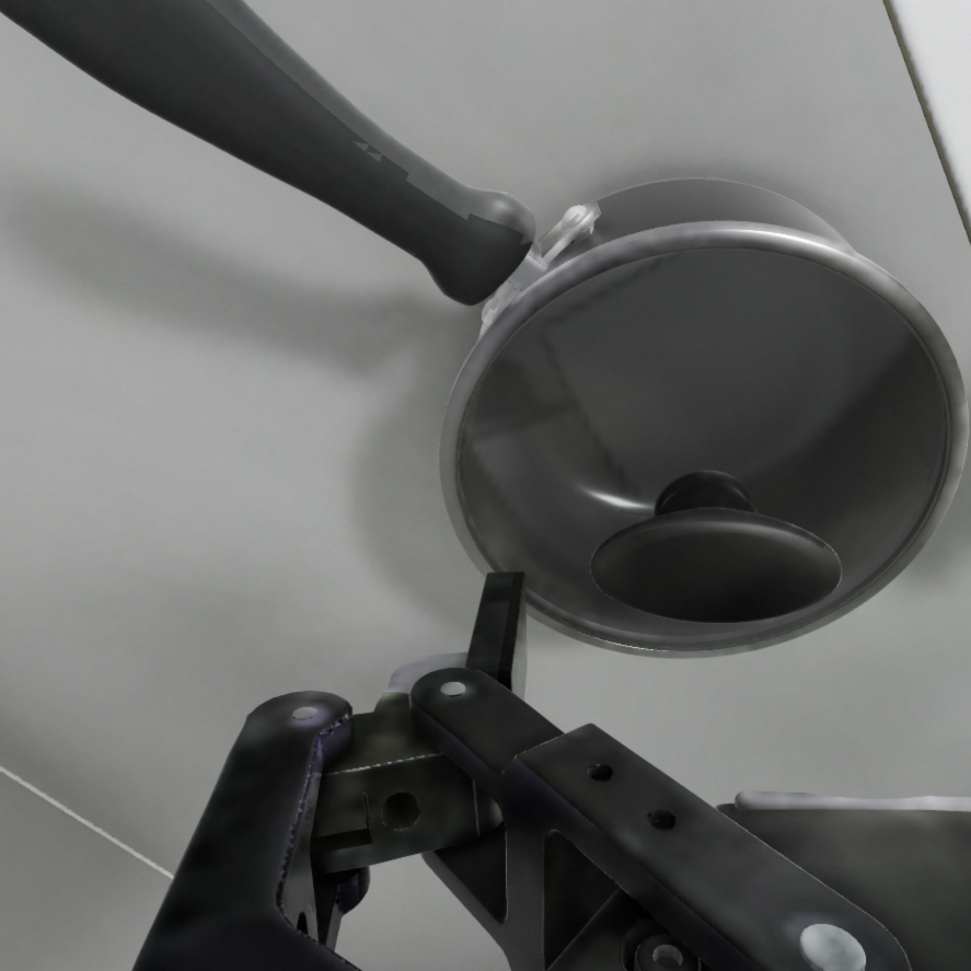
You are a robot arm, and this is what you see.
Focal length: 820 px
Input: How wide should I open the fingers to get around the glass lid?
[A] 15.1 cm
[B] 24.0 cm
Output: A
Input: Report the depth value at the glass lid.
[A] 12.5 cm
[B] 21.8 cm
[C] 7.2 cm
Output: B
